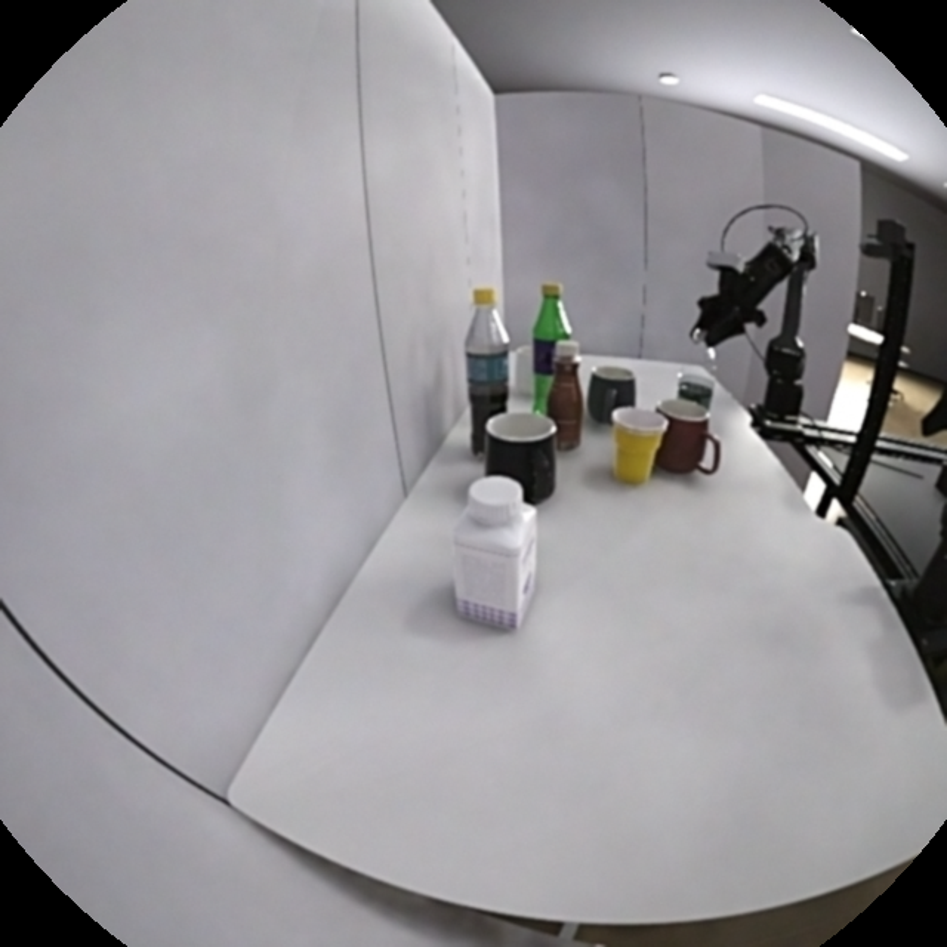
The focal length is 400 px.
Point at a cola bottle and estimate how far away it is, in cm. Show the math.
Location: (484, 398)
Endpoints: (466, 372), (508, 372)
Size in pixels = 508 - 466 = 42 px
Physical size ≈ 5.7 cm
Depth = focal length · physical size / size in pixels = 400 · 5.7 / 42 = 54.3 cm
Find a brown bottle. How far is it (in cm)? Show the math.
Location: (565, 375)
Endpoints: (561, 451), (570, 340)
Size in pixels = √((570 - 561)² + (451 - 340)²) = 111 px
Physical size ≈ 16.3 cm
Depth = focal length · physical size / size in pixels = 400 · 16.3 / 111 = 58.7 cm
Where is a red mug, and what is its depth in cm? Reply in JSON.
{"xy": [688, 435], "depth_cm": 49.1}
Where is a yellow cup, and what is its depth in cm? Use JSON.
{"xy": [642, 444], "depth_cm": 47.6}
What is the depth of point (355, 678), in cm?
29.0
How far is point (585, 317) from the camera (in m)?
1.077
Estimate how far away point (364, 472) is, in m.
0.410
